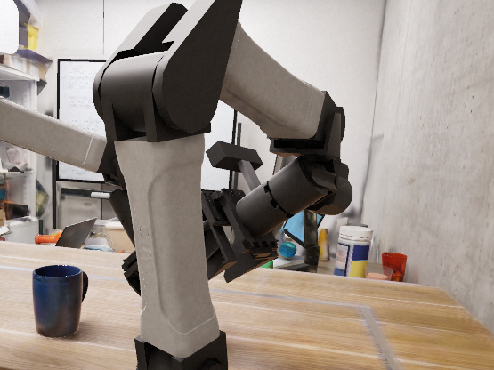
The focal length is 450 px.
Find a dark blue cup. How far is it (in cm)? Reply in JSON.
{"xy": [53, 291], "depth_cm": 73.2}
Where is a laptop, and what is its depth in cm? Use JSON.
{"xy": [70, 235], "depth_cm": 164.4}
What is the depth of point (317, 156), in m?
0.55
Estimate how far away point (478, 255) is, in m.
1.00
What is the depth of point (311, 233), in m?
1.52
